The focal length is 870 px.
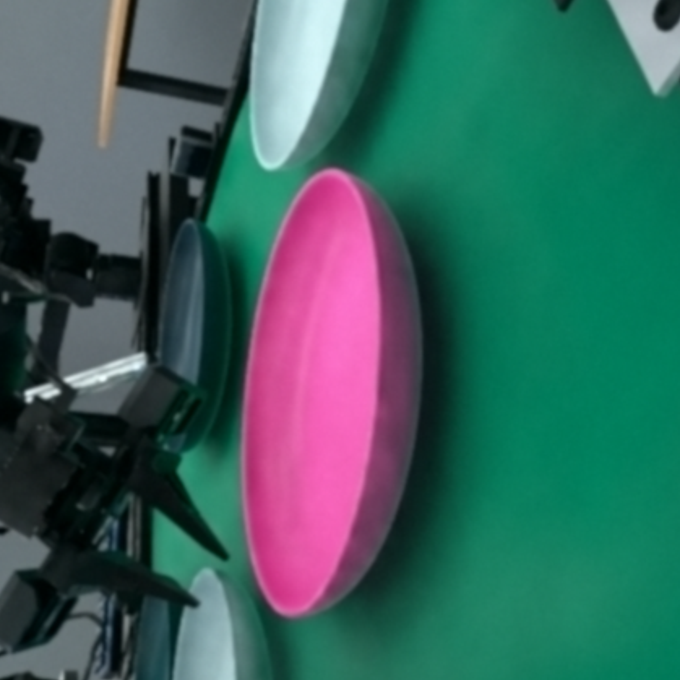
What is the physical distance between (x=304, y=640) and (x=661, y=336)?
0.293 m

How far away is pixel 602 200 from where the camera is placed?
245 mm

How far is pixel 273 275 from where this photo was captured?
0.466 metres

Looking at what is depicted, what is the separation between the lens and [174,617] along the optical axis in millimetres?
652

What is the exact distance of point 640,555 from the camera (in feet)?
0.694

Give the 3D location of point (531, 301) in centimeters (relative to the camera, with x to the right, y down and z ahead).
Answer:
(6.0, -1.2, 27.4)

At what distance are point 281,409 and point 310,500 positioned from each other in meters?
0.062

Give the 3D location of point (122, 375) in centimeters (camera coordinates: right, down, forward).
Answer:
(-25.4, 4.2, 100.9)

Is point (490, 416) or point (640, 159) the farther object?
point (490, 416)

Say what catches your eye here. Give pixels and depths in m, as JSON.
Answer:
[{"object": "magenta plate", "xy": [354, 370], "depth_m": 0.400}, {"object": "white plate", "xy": [320, 18], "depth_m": 0.523}]

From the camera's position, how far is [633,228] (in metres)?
0.231

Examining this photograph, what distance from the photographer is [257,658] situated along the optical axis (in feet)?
1.489

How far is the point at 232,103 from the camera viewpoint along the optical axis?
28.54 inches

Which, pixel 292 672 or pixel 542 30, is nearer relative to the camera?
pixel 542 30

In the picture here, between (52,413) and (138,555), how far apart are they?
56.5 centimetres

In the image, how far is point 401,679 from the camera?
329 mm

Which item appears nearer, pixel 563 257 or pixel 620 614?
pixel 620 614

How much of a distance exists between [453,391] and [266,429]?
183 millimetres
